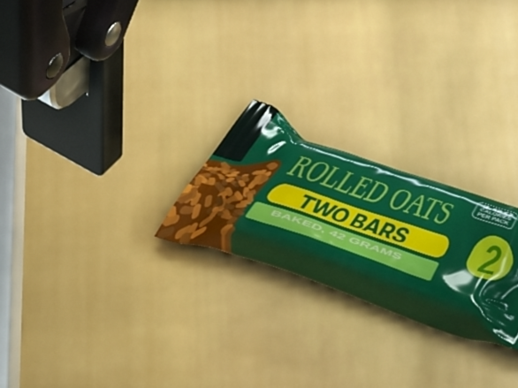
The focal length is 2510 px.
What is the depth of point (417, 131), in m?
0.85
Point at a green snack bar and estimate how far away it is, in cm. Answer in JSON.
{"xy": [377, 245], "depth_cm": 79.0}
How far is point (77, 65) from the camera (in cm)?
48.7
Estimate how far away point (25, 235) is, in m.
0.81
